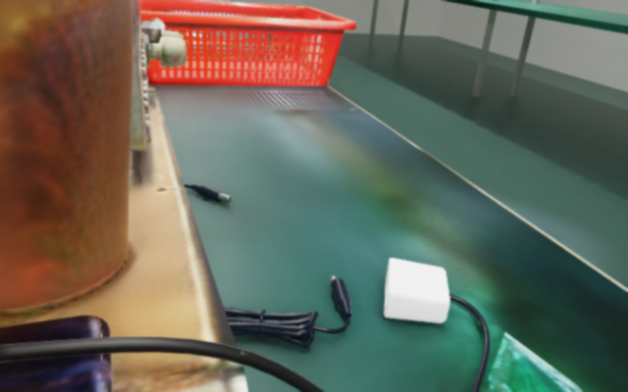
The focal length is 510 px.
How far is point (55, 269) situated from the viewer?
6.72 inches

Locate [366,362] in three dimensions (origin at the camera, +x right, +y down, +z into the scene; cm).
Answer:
(2.8, 8.8, 27.2)

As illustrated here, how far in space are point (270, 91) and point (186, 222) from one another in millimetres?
580

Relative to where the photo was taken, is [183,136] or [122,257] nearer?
[122,257]

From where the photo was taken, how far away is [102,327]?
0.159 metres

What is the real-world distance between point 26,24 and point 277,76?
0.695m

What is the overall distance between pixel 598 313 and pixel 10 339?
327mm

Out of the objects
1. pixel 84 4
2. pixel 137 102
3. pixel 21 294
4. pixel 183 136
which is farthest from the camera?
pixel 183 136

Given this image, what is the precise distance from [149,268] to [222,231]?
0.597 ft

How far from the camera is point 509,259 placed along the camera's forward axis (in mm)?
382

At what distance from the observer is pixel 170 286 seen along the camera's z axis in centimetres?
19.3

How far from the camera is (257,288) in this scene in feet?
1.061

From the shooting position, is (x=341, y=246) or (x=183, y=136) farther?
(x=183, y=136)

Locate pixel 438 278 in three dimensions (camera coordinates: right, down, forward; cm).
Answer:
(7.6, 5.1, 31.3)

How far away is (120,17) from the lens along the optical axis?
0.160 meters

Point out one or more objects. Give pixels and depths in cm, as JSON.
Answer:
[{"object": "black power cable", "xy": [287, 326], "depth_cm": 27.3}, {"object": "white block", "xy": [410, 279], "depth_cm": 30.8}, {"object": "black power cord", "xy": [467, 305], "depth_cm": 31.0}]

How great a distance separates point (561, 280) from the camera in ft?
1.182

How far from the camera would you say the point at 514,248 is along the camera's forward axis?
0.398 meters
